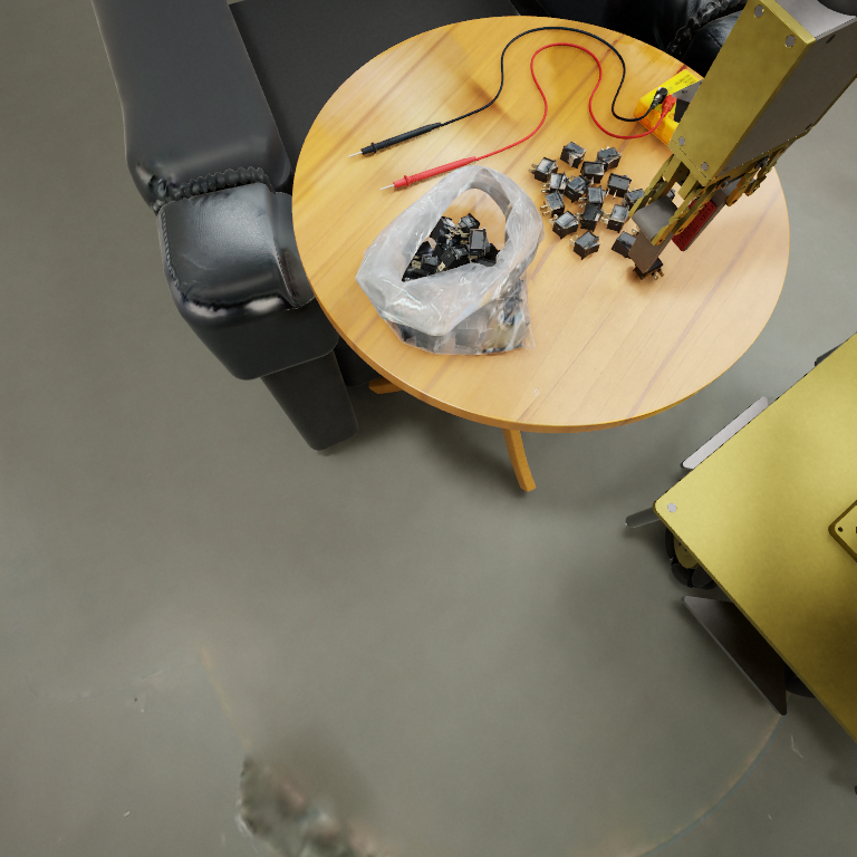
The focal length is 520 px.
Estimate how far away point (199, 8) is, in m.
0.55
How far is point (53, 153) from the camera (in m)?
1.20
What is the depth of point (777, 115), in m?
0.30
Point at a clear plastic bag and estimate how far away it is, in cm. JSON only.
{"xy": [396, 275], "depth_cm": 40.8}
